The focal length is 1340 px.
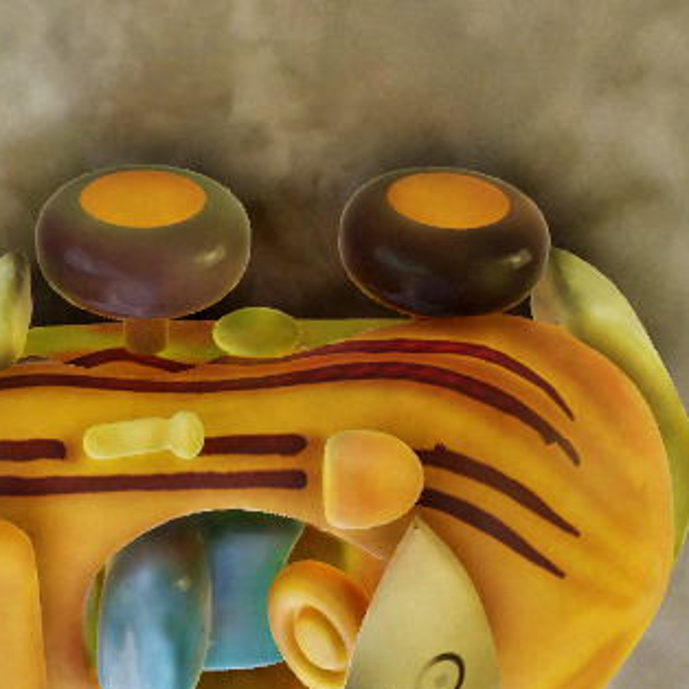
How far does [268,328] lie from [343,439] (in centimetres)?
3.2

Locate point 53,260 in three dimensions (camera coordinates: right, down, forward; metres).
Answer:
(-0.039, -0.011, 0.179)

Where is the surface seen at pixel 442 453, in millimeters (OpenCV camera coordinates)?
(12, 14, 170)

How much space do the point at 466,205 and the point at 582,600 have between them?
0.057 m

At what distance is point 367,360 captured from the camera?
7.04 inches

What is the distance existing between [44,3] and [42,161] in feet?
0.080

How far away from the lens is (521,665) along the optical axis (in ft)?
0.603

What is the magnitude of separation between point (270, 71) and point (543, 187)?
0.047m

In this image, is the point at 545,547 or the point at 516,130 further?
the point at 516,130

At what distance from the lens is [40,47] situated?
0.188 metres

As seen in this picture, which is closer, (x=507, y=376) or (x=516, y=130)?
(x=507, y=376)

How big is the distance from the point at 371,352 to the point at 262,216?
0.124 ft

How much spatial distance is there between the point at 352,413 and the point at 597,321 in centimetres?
4.1

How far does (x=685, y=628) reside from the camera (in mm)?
268

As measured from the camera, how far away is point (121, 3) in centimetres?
18.6

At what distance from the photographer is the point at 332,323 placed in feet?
0.678

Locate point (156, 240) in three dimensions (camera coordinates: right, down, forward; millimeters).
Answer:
(-25, -14, 177)

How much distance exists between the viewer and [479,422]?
17.2 cm

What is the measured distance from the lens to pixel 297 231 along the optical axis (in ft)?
0.687

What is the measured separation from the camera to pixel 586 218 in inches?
8.41
